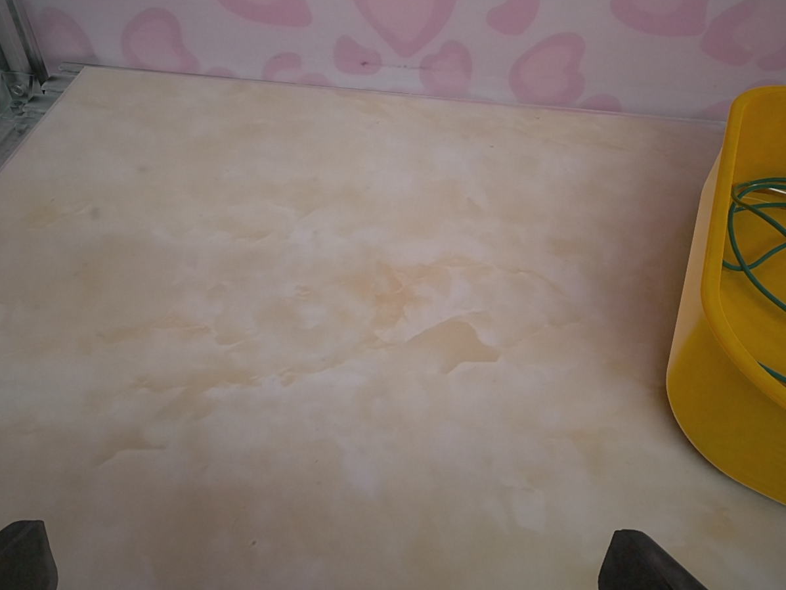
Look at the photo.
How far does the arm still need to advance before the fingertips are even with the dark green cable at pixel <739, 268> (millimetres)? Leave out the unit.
212
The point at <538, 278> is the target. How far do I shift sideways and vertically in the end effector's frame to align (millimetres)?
right by 99 / down by 63
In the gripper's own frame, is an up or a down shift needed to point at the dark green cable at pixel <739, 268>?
down
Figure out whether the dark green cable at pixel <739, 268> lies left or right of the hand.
right
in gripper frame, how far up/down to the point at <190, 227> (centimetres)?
down by 4.4
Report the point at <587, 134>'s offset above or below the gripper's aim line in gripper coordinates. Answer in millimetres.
down by 22
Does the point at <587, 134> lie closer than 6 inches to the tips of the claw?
no
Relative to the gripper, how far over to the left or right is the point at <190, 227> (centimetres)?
left by 8.8
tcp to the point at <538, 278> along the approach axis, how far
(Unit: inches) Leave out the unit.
8.3
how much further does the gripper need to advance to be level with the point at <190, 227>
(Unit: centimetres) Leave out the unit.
23.4
